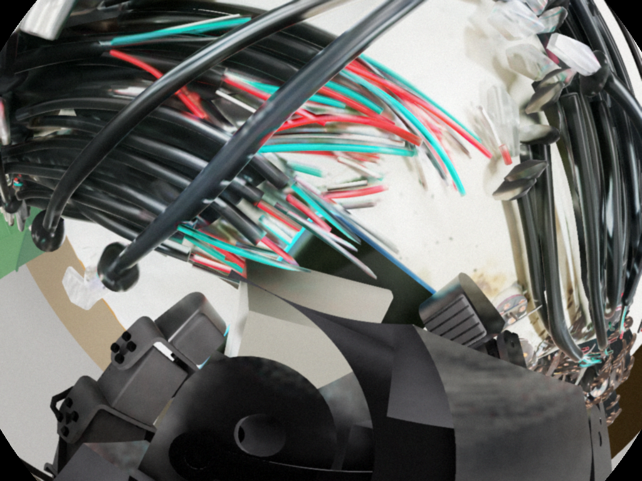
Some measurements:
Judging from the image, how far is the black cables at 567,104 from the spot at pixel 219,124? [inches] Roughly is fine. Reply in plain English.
As the crow flies, the black cables at 567,104 to the spot at pixel 219,124 is 5 inches.
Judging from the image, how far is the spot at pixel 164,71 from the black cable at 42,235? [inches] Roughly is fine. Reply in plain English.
As the crow flies, the spot at pixel 164,71 to the black cable at 42,235 is 5 inches.
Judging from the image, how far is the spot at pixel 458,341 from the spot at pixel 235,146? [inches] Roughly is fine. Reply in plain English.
As the crow flies, the spot at pixel 458,341 to the spot at pixel 235,146 is 4 inches.
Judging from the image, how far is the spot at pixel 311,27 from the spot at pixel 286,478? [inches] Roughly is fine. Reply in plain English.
As the crow flies, the spot at pixel 311,27 to the spot at pixel 286,478 is 4 inches.
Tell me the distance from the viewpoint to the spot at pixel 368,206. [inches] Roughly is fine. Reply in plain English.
From the lens, the spot at pixel 368,206 is about 4 inches away.
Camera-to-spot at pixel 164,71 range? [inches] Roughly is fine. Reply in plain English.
The spot at pixel 164,71 is at a depth of 3 inches.
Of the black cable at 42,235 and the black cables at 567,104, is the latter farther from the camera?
Nope
